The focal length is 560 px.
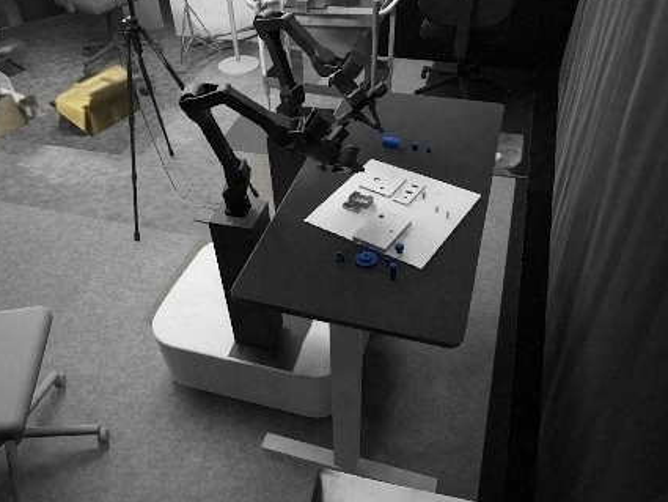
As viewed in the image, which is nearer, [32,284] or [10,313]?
[10,313]

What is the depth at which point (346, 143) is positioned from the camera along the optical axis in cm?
197.3

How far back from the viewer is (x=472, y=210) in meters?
1.681

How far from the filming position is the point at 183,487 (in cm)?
193.7

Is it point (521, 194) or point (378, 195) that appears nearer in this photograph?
point (378, 195)

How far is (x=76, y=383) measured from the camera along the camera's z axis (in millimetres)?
2282

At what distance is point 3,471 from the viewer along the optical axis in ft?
6.514

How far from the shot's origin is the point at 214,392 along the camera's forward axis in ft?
7.163

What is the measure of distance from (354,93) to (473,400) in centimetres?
125.6

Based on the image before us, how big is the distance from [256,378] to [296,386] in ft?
0.503

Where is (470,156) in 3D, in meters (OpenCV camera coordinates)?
(0.448, -0.308, 1.894)

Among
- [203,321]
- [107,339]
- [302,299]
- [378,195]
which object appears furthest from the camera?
[107,339]

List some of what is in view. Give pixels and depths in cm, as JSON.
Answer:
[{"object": "light stand", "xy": [135, 29], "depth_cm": 258.0}, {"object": "white task board", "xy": [385, 214], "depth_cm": 164.1}]

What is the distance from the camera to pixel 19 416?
1.585 metres

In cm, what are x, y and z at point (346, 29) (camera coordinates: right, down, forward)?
(6.2, -115.8, 303.8)

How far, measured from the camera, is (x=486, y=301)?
2.597 meters

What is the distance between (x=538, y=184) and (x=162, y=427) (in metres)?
2.368

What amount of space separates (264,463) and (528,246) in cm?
168.3
